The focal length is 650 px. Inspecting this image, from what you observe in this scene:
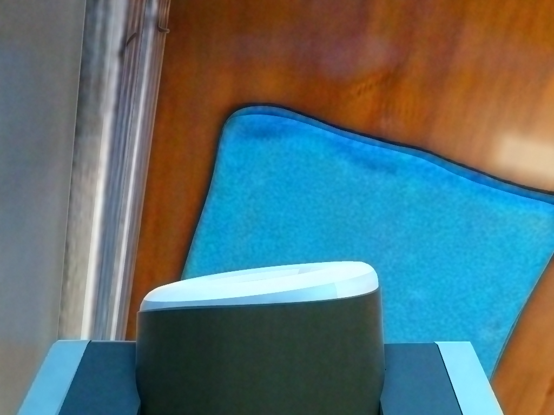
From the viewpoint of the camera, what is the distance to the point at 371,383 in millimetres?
78

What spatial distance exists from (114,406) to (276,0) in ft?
0.467

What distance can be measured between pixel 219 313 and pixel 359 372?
0.018m

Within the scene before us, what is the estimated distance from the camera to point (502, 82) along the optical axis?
188 mm

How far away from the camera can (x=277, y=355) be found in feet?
0.233

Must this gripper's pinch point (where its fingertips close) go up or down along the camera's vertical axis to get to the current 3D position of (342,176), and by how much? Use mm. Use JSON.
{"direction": "up", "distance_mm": 34}

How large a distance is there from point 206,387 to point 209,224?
141 mm

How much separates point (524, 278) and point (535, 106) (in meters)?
0.052

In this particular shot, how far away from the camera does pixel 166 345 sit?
0.076m

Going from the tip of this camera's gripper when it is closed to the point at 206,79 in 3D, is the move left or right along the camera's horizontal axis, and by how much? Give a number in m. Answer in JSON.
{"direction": "left", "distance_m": 0.020}

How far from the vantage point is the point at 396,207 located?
19.9cm

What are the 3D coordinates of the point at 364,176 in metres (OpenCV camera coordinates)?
(0.026, -0.009, 0.197)

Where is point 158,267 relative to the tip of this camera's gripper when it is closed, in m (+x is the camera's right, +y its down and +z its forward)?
(-0.040, -0.003, 0.131)

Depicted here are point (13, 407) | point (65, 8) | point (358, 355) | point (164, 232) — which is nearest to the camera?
point (358, 355)

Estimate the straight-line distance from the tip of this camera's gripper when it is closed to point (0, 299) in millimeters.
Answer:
84

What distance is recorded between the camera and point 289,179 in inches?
7.93

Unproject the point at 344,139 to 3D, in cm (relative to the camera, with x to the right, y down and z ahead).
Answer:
(2.0, -2.0, 19.4)

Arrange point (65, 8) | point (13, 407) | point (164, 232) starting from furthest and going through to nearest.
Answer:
point (164, 232), point (13, 407), point (65, 8)

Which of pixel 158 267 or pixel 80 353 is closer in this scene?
pixel 80 353

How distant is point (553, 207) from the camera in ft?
0.623

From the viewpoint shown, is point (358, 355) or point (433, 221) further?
point (433, 221)

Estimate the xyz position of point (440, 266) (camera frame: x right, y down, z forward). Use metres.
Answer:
(0.051, 0.018, 0.204)

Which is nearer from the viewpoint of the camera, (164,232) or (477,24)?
(477,24)

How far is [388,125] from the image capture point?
0.650 feet

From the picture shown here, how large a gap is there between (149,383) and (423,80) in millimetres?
141

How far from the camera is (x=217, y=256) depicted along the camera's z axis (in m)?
0.216

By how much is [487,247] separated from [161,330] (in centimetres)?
14.4
